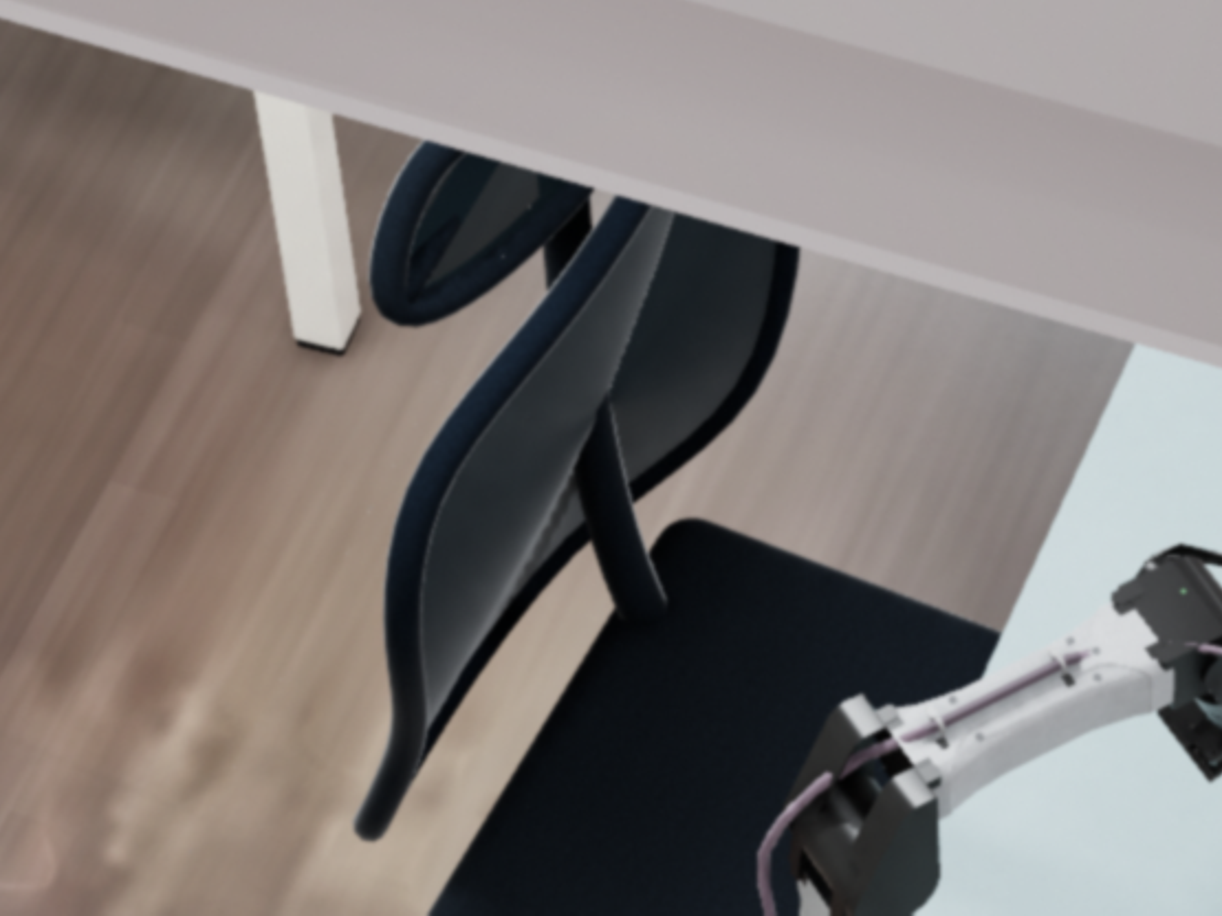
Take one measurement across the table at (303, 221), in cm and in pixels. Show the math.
True size ≈ 6.4 cm
Edges: (277, 226), (345, 215)
Size in the image = √((345 - 277)² + (226 - 215)²) = 69 px
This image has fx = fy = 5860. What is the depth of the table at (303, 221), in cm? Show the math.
Distance from the camera = focal length × true size / size in the image = 5860 × 6.4 / 69 = 543.5 cm
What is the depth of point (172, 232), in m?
5.498
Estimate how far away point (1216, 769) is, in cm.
385.5
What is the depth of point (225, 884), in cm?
505.3
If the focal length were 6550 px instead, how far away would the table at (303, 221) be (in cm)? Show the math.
Distance from the camera = focal length × true size / size in the image = 6550 × 6.4 / 69 = 607.5 cm
